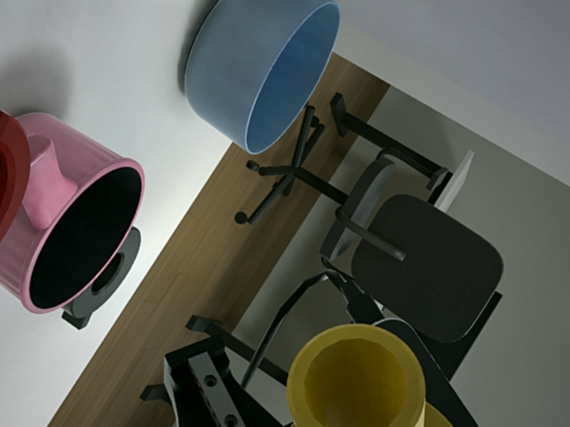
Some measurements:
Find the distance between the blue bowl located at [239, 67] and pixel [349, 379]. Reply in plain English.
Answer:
The distance separating the blue bowl located at [239, 67] and pixel [349, 379] is roughly 37.6 cm.
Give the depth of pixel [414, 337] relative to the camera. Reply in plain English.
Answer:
The range from the camera to pixel [414, 337] is 31.5 cm.
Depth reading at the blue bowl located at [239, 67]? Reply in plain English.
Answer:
Relative to the camera, the blue bowl located at [239, 67] sits at a depth of 49.5 cm.
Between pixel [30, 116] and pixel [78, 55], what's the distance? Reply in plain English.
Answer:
Pixel [30, 116] and pixel [78, 55] are 4.2 cm apart.
